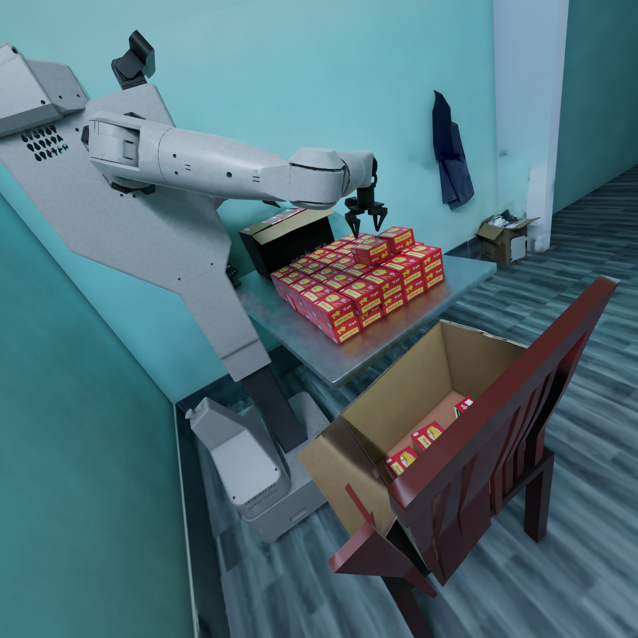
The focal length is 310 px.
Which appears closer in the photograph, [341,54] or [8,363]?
[8,363]

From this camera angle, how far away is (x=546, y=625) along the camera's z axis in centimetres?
90.3

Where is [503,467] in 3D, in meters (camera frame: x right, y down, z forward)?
(0.442, 0.356, 0.736)

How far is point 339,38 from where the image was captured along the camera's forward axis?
66.44 inches

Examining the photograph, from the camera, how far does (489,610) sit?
0.964m

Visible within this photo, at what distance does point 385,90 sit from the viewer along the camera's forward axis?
1.897 meters

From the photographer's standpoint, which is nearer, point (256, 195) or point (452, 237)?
point (256, 195)

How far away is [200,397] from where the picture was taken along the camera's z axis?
2055mm

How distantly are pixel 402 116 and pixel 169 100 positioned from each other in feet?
4.587

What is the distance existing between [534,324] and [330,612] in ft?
6.025

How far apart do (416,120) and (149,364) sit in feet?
7.640

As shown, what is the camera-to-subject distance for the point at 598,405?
54.16 inches

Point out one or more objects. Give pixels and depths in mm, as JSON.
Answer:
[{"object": "carton", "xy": [505, 252], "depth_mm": 2472}, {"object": "chair", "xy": [477, 445], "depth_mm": 387}, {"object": "biscuit box", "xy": [366, 251], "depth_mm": 1068}]

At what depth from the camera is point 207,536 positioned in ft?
4.563

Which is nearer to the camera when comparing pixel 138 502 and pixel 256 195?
pixel 256 195

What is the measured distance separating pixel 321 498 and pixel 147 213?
1.258m

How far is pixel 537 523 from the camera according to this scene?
0.994m

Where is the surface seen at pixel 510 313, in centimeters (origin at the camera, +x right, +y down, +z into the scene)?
(128.3, -3.8, 205.8)
